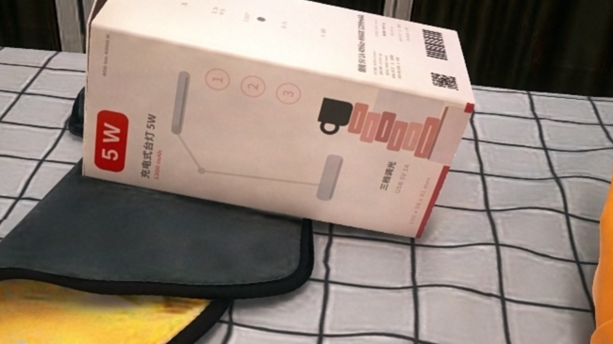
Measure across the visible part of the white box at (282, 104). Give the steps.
Physical size ≈ 19.8 cm
Edges: (86, 65), (461, 140)
Apparent size = sqrt((461 - 86)^2 + (140 - 65)^2) = 382 px
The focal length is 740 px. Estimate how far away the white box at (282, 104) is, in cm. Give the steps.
Depth = focal length * physical size / apparent size = 740 * 19.8 / 382 = 38.4 cm
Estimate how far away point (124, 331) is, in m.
0.351
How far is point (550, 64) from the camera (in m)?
0.967
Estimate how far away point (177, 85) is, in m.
0.383
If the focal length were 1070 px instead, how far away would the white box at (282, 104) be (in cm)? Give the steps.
Depth = focal length * physical size / apparent size = 1070 * 19.8 / 382 = 55.5 cm
